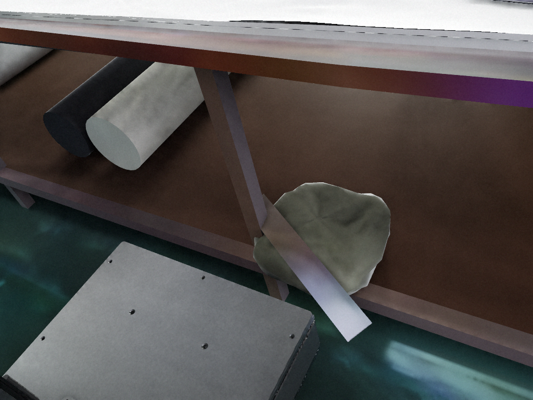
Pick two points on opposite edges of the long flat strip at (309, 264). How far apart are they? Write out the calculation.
True size ≈ 6.1 cm
Endpoints: (296, 275), (317, 258)
Apparent size = √((317 - 296)² + (275 - 258)²) = 27 px
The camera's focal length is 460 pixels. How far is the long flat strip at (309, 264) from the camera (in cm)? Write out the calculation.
Distance = focal length × true size / apparent size = 460 × 6.1 / 27 = 103.9 cm
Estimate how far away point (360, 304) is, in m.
1.10
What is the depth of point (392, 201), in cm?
126.1
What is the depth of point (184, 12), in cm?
76.0
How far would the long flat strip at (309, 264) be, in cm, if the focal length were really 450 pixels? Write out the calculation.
Distance = focal length × true size / apparent size = 450 × 6.1 / 27 = 101.7 cm
